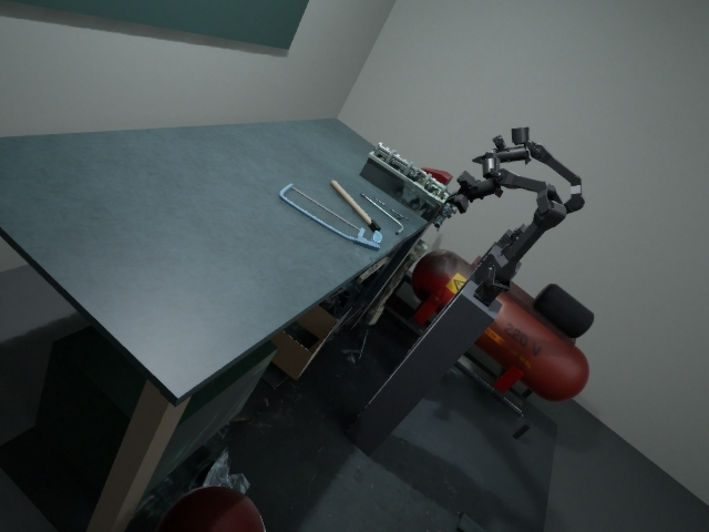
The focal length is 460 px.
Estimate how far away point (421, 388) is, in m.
1.749
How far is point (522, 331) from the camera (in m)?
2.449
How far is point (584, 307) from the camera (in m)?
2.397
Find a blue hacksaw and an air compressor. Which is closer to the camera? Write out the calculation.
Blue hacksaw: at (369, 244), depth ≈ 147.2 cm
Air compressor: at (535, 326), depth ≈ 247.4 cm
Comparison: 147.2 < 247.4
Answer: blue hacksaw
